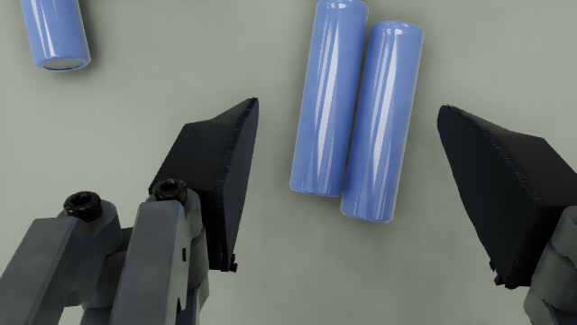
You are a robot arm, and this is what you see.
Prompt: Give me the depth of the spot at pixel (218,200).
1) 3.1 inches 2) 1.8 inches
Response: 1

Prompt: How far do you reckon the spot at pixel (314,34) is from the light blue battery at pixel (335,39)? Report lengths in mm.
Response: 9 millimetres

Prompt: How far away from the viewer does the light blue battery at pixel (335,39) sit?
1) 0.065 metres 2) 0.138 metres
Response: 2

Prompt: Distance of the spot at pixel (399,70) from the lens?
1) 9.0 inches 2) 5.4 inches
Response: 2

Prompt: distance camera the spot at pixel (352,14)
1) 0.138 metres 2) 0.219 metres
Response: 1

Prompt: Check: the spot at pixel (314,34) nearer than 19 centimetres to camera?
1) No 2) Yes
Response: 2

